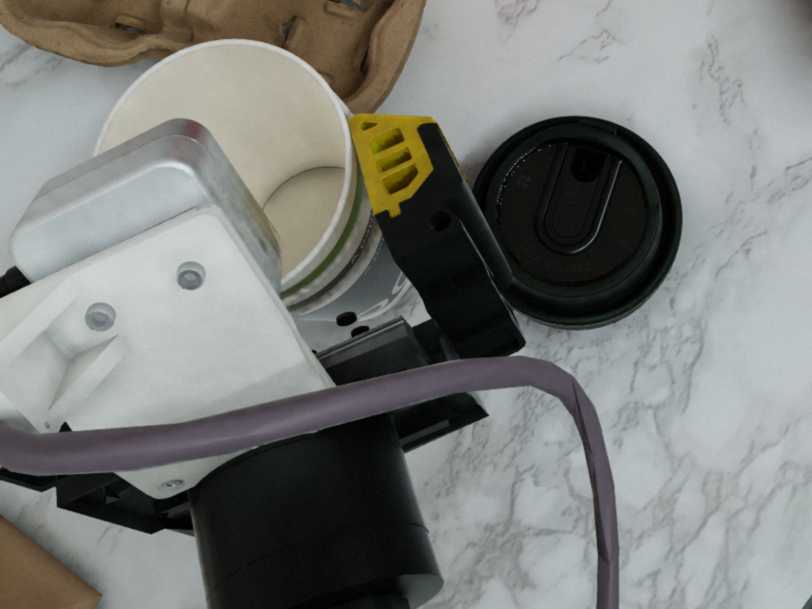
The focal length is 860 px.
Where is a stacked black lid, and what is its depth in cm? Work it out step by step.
Position in the image: (604, 233)
Opposite edges: (554, 117), (611, 321)
Apparent span = √((611 − 554)² + (321 − 117)²) = 212 px
True span ≈ 9.0 cm
Distance from the camera = focal length × true span ÷ apparent span = 860 × 9.0 ÷ 212 = 36.5 cm
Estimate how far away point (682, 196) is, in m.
0.395
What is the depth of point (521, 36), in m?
0.423
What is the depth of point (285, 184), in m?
0.379
